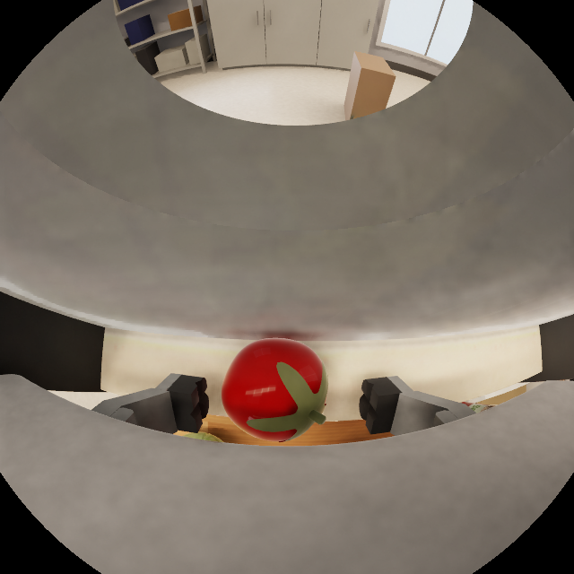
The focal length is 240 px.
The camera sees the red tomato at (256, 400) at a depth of 68mm.
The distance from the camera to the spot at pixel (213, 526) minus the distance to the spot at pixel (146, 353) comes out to -91mm.
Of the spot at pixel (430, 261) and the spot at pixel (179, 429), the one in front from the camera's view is the spot at pixel (430, 261).
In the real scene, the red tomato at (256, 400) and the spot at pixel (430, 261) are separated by 65mm, point to point.
